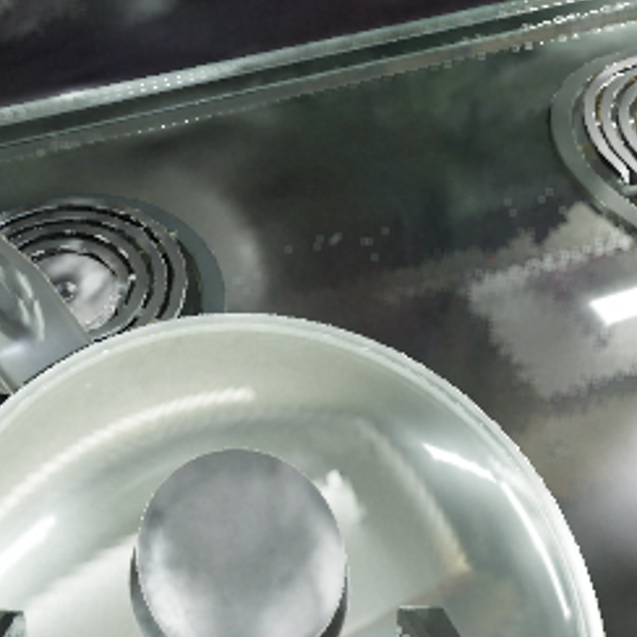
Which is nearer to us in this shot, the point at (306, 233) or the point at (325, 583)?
The point at (325, 583).

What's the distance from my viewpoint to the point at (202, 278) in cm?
33 cm.

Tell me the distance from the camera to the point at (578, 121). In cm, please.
49 cm.

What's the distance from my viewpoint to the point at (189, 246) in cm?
35 cm.

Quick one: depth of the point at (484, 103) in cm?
48 cm.

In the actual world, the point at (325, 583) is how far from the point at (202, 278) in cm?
25 cm.

